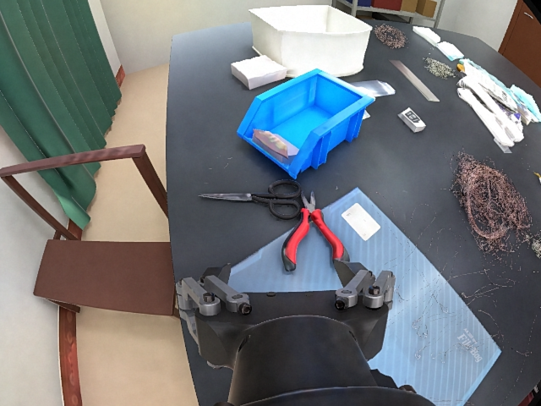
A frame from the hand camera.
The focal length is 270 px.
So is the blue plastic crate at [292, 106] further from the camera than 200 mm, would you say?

yep

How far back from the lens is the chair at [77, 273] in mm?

759 mm

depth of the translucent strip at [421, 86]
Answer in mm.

555 mm

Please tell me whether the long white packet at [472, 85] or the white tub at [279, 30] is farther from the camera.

the long white packet

